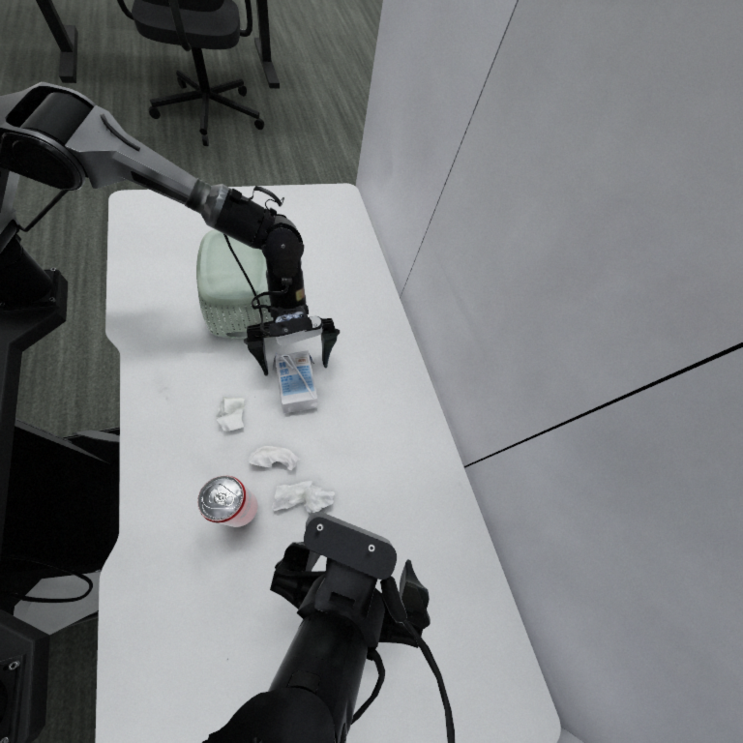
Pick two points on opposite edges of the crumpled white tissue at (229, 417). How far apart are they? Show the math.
Physical span ≈ 6.3 cm
Edges: (229, 431), (230, 397)
Span in pixels = √((230 − 229)² + (431 − 397)²) = 34 px
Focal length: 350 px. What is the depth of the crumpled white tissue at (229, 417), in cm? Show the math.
Distance = focal length × physical span / span in pixels = 350 × 6.3 / 34 = 64.9 cm
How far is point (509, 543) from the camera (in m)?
0.56
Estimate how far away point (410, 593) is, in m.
0.32
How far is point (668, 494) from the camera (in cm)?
30.7
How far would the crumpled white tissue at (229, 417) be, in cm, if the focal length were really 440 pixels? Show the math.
Distance = focal length × physical span / span in pixels = 440 × 6.3 / 34 = 81.5 cm
